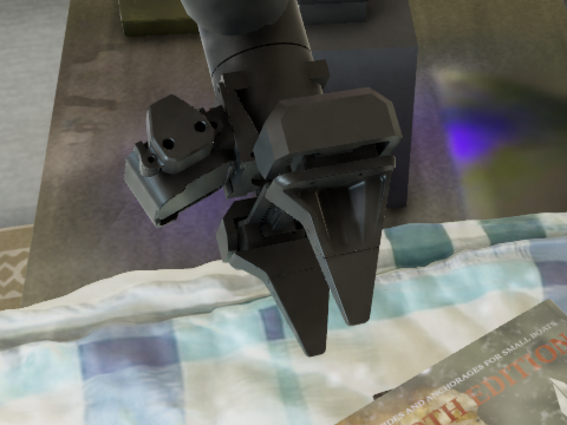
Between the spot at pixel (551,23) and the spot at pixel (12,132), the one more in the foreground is the spot at pixel (551,23).
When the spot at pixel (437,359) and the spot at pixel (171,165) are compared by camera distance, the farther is the spot at pixel (437,359).
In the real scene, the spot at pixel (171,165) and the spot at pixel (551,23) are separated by 81.8 cm, point to point.
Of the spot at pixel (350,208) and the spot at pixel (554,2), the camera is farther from the spot at pixel (554,2).
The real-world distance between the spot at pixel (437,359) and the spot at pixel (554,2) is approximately 74.1 cm.
